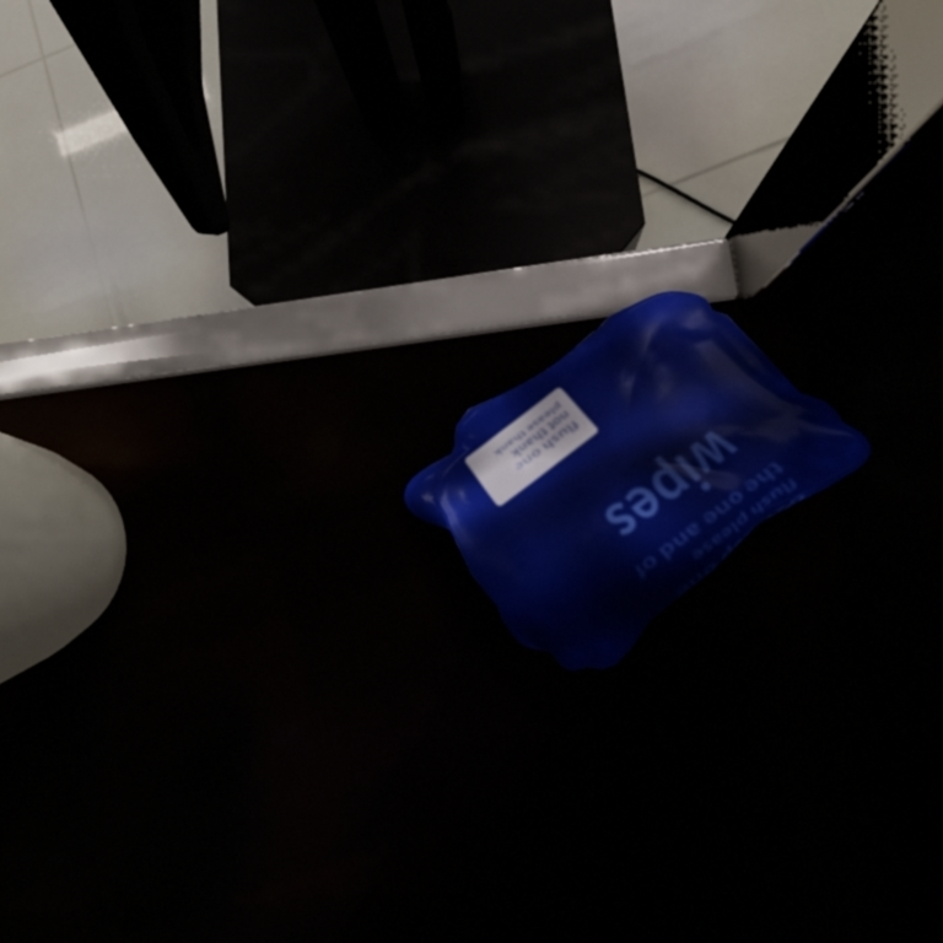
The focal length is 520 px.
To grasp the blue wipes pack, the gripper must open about seven centimetres.
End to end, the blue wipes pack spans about ten centimetres.
